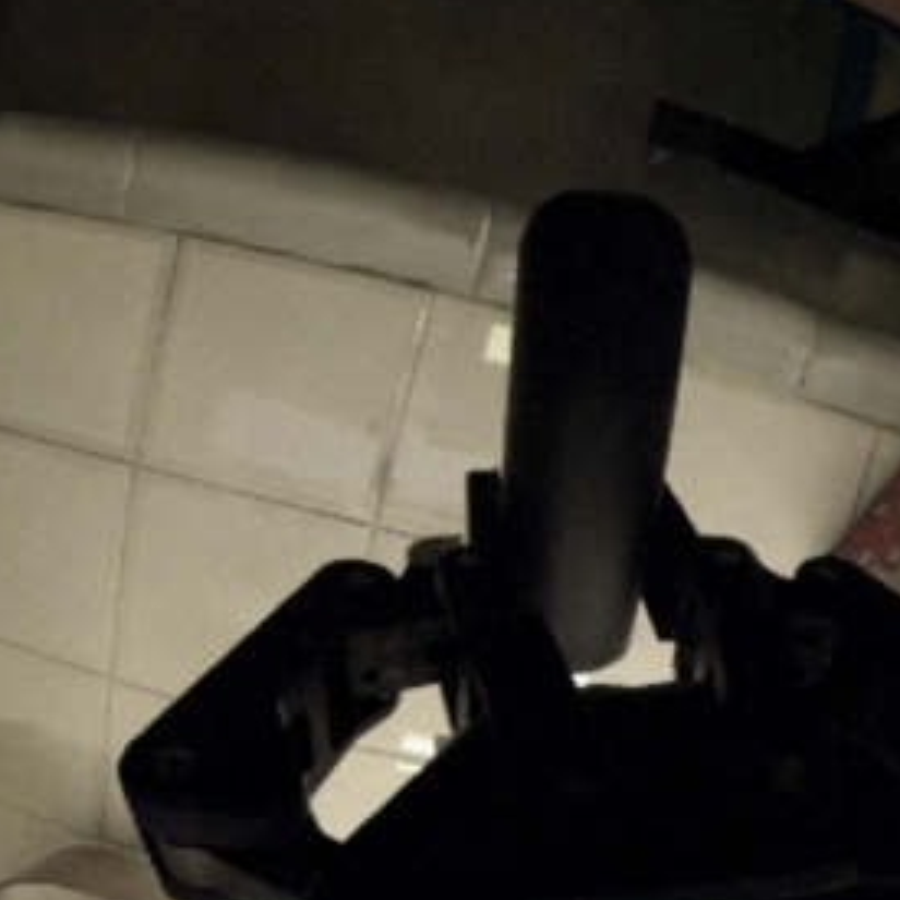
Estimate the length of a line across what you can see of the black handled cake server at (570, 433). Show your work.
Actual size ≈ 3.1 cm
Edge pixels: (504, 428), (670, 442)
Apparent size = √((670 - 504)² + (442 - 428)²) = 167 px
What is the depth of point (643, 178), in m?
1.17
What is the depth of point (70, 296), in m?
0.30
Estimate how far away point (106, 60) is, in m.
1.11
